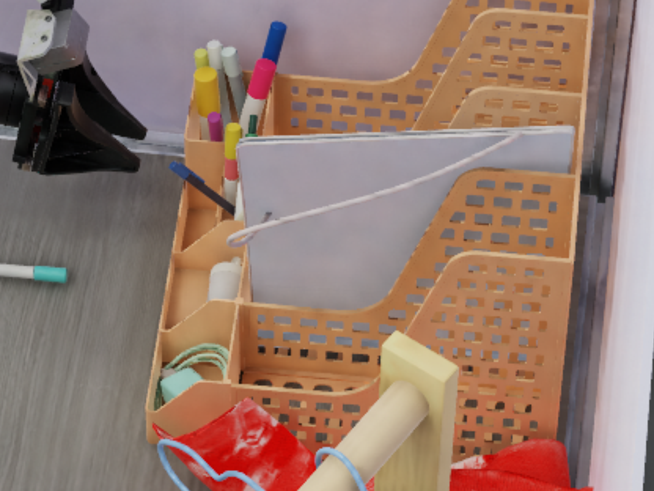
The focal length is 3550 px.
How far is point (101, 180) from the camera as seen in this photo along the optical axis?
2.975m

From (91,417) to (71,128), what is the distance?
0.756 ft

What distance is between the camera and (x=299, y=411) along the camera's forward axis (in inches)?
108.26

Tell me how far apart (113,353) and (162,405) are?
0.067 meters

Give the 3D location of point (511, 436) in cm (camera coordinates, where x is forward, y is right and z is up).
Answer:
(281.3, 14.6, -15.1)

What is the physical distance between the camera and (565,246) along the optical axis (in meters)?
2.686

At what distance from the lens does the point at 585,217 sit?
2955 mm

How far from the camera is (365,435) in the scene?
6.913 ft

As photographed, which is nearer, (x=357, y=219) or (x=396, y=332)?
(x=396, y=332)

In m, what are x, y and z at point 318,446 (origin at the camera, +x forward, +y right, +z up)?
(2.783, -0.007, -0.157)

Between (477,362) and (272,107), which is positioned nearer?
(477,362)

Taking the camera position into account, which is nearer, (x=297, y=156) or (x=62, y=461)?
(x=297, y=156)

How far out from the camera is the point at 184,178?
2.855 metres

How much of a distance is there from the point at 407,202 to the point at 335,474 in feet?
2.002

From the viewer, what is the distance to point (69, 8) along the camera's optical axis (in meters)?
2.749

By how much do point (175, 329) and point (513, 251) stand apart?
0.969ft

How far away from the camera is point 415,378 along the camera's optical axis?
2.124 m
